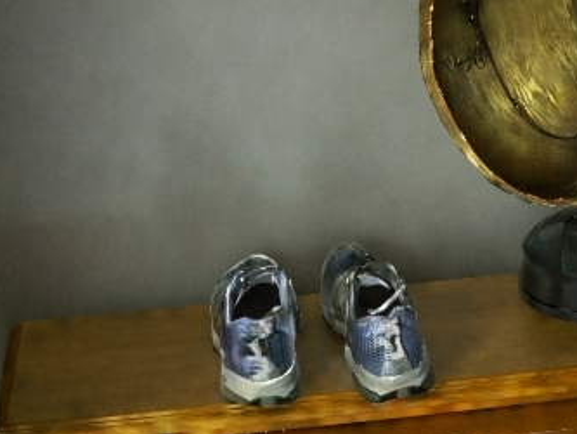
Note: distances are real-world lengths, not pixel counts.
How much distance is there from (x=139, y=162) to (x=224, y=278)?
6.46 inches

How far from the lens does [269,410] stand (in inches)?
67.95

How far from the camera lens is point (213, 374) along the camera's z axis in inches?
70.30

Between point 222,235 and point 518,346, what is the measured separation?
0.381 m

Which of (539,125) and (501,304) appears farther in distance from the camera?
(501,304)

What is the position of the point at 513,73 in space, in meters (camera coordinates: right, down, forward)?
(0.210, -0.134, 1.529)

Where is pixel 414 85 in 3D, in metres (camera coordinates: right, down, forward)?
(0.143, -0.148, 1.862)

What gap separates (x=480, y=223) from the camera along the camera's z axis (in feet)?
6.380

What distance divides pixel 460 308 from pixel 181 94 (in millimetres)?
397

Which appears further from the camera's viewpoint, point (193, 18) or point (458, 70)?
point (193, 18)

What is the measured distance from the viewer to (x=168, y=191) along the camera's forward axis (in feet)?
6.247

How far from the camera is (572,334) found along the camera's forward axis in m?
1.794

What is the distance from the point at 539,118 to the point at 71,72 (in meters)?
0.556

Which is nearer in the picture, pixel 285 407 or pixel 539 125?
pixel 539 125

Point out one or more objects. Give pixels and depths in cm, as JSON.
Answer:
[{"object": "sneaker", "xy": [395, 361], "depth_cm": 167.2}, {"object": "hat", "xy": [564, 51], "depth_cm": 150.2}]

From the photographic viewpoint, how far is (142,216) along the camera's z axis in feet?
6.286

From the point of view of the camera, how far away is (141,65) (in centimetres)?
183.4

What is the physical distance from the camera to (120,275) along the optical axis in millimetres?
1948
